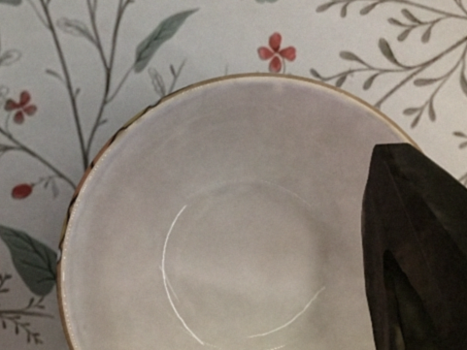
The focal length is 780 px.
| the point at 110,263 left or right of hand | left |
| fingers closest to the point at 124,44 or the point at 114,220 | point at 114,220 |
